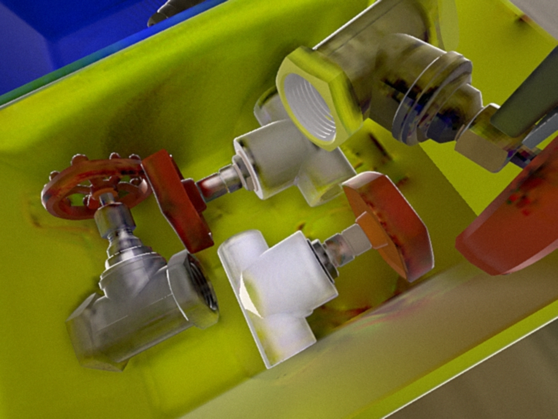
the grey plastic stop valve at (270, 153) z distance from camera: 160 mm.
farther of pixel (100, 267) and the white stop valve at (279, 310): Pixel (100, 267).
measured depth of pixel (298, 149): 163 mm.
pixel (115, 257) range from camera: 153 mm.
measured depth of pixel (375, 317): 149 mm.
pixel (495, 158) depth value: 65 mm.
